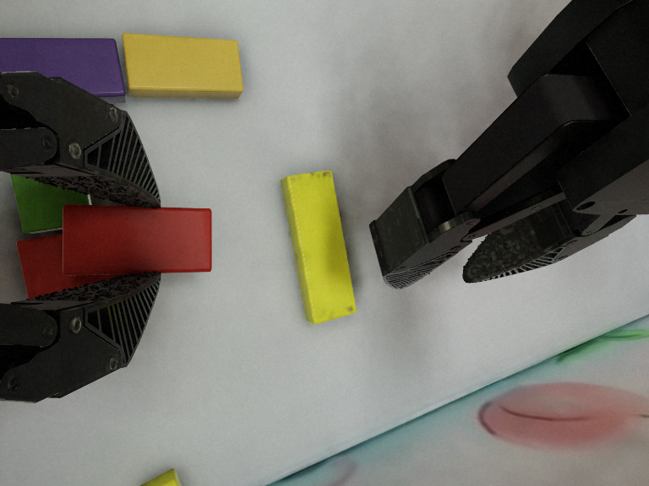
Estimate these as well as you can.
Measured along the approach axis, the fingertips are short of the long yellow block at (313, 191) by 2.7 inches.
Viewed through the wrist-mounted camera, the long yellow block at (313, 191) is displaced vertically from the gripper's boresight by 1.2 inches up.
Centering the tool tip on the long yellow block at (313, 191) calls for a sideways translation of 2.7 inches right.
